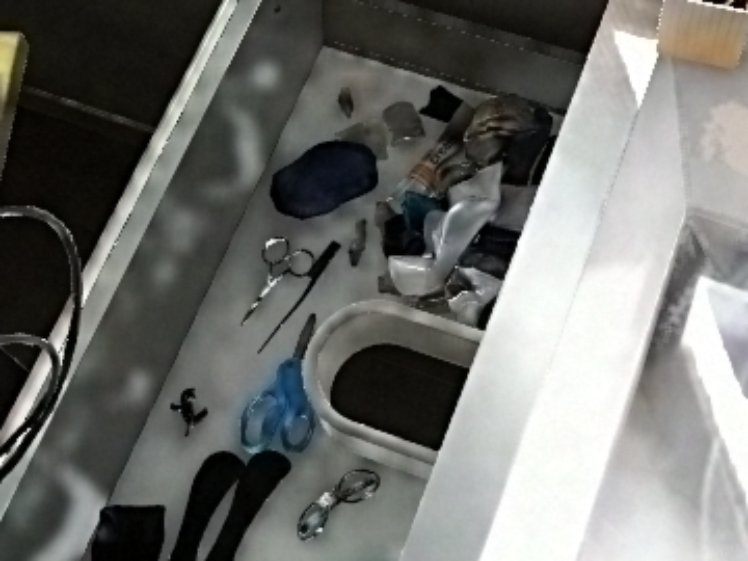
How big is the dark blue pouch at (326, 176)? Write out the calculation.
Actual span ≈ 10.6 cm
Endpoints: (274, 204), (373, 152)
Span in the image = √((373 − 274)² + (204 − 152)²) = 112 px
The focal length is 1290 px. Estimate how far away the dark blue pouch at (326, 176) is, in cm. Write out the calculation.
Distance from the camera = focal length × actual span / span in the image = 1290 × 10.6 / 112 = 122.1 cm
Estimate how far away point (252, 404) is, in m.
1.143
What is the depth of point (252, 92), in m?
1.165
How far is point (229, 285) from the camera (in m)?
1.206
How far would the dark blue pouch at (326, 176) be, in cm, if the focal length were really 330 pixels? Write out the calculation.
Distance from the camera = focal length × actual span / span in the image = 330 × 10.6 / 112 = 31.2 cm
